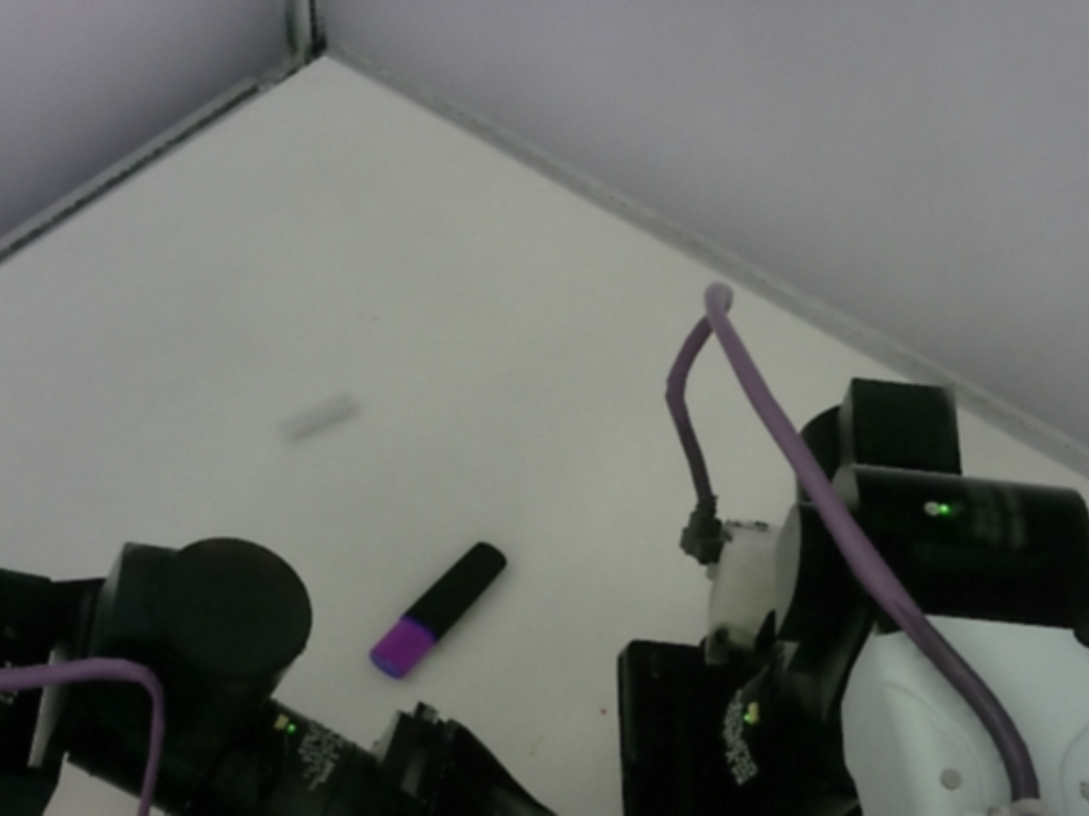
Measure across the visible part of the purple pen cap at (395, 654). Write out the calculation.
Real size ≈ 3.3 cm
Endpoints: (380, 670), (421, 629)
Apparent size = √((421 - 380)² + (670 - 629)²) = 58 px
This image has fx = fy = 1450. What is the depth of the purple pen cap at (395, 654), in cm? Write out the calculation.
Depth = focal length × real size / apparent size = 1450 × 3.3 / 58 = 82.5 cm
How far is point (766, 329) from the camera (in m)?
1.078
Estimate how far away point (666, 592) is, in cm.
91.9
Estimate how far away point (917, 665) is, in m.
0.358
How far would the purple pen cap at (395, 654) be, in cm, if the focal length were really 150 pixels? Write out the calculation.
Depth = focal length × real size / apparent size = 150 × 3.3 / 58 = 8.5 cm
